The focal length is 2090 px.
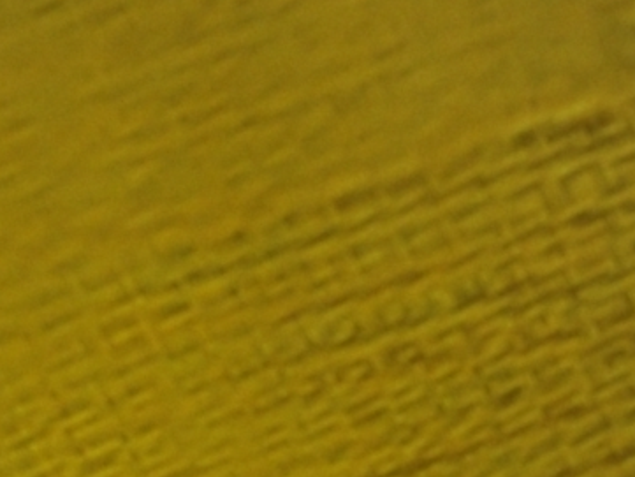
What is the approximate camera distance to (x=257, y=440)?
83 mm

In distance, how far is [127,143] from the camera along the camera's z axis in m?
0.078

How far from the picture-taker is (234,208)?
0.079m

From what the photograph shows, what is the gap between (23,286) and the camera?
0.262 feet

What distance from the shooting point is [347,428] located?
0.271 feet

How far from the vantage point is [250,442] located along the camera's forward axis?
0.272ft

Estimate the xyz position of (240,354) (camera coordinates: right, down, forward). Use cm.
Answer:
(-0.3, 0.5, 8.1)

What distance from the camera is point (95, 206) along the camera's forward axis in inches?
3.10

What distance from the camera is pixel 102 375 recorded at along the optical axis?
0.082m

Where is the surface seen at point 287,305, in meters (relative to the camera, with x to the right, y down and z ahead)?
(-0.001, 0.003, 0.080)

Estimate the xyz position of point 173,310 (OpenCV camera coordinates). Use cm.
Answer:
(-0.6, 0.3, 8.0)

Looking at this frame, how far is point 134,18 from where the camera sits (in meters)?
0.076

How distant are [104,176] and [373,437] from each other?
1.5 centimetres
